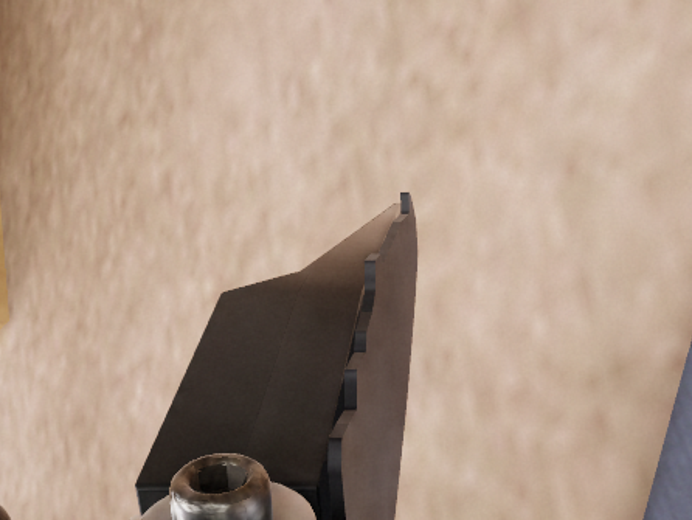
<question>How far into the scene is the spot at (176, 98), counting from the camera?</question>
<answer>About 48.2cm</answer>
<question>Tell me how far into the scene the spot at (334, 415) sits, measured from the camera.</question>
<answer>About 8.3cm</answer>
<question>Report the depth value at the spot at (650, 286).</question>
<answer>About 28.9cm</answer>
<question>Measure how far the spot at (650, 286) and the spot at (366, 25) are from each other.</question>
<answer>About 13.9cm</answer>
